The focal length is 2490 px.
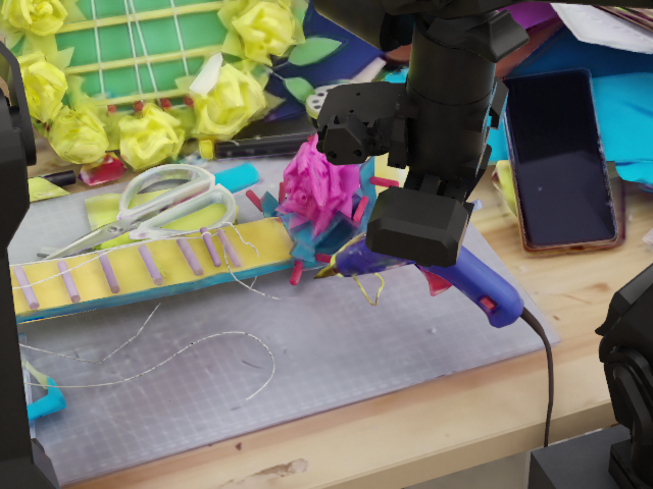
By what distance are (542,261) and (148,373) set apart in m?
0.319

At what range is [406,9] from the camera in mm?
1595

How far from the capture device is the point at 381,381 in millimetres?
1783

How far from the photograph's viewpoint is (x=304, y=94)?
78.99 inches

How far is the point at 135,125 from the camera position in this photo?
1959mm

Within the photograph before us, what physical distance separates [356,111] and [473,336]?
0.229 meters

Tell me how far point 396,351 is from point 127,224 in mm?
239

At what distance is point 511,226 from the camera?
192.0 centimetres

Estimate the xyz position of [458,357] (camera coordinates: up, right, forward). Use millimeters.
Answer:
(-82, 96, 1804)

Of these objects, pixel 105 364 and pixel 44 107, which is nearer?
pixel 105 364

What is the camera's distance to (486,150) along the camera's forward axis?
1741 mm

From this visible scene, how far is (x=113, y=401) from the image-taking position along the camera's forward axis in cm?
176.5

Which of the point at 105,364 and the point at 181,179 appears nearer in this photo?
the point at 105,364

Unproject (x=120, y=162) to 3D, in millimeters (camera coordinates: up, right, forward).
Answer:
(65, -163, 1972)

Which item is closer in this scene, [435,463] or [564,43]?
[435,463]

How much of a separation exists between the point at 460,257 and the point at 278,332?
0.523 feet

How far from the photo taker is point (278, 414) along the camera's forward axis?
5.765 feet
